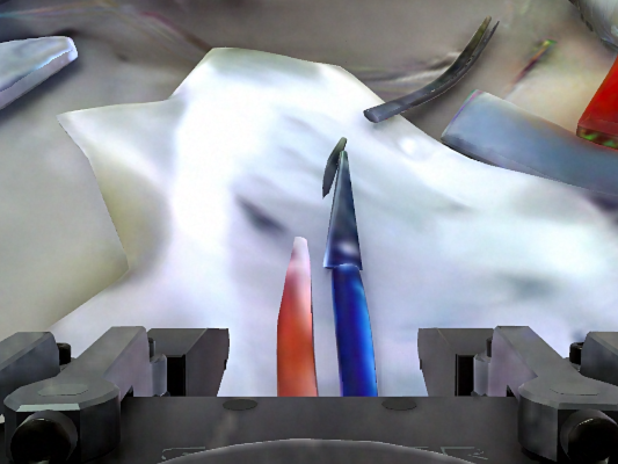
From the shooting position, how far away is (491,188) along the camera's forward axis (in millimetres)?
243

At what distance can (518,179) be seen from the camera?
0.804 feet

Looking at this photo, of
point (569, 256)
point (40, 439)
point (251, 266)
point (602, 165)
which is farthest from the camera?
point (602, 165)

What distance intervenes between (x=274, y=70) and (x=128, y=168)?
0.226 ft

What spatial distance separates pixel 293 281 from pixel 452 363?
0.266 ft

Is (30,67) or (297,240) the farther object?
(30,67)

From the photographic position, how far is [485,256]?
0.732 feet

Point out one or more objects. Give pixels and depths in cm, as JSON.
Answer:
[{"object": "small white slab", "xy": [31, 58], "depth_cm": 25.7}, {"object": "tweezers", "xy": [459, 72], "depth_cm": 28.1}, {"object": "thread snips", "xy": [356, 383], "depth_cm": 17.9}]

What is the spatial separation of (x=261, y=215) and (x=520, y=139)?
0.357ft

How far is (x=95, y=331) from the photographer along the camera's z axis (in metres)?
0.18

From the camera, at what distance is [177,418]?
80 millimetres

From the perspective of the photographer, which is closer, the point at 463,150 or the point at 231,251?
the point at 231,251

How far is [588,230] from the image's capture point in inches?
8.79

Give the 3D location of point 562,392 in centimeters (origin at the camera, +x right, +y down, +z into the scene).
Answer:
(2.5, 1.6, 6.7)

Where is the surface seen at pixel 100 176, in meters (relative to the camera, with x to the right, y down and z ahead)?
(-0.062, -0.016, 0.201)

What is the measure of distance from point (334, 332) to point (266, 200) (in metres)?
0.05

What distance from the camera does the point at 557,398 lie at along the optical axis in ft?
0.21

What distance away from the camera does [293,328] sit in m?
0.19
